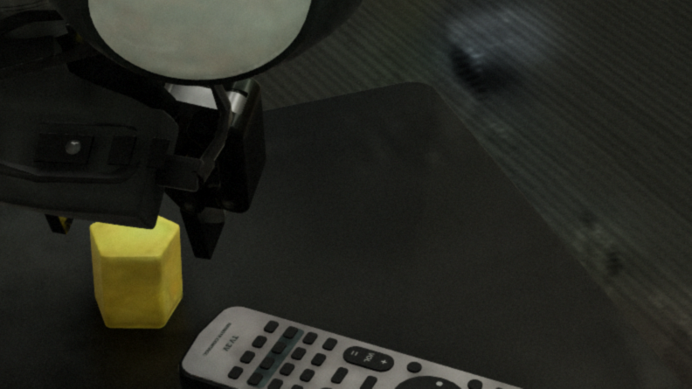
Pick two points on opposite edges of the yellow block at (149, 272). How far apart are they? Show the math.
Actual size ≈ 3.9 cm
Endpoints: (93, 277), (181, 270)
Size in pixels = √((181 − 93)² + (277 − 270)²) = 88 px
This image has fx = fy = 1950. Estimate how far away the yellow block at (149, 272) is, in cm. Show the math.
Depth = focal length × actual size ÷ size in pixels = 1950 × 3.9 ÷ 88 = 86.4 cm
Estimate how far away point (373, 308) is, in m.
0.877
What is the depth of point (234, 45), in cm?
55.7
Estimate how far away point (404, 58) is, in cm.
274.1
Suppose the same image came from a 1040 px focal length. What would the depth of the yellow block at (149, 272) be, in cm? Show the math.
Depth = focal length × actual size ÷ size in pixels = 1040 × 3.9 ÷ 88 = 46.1 cm
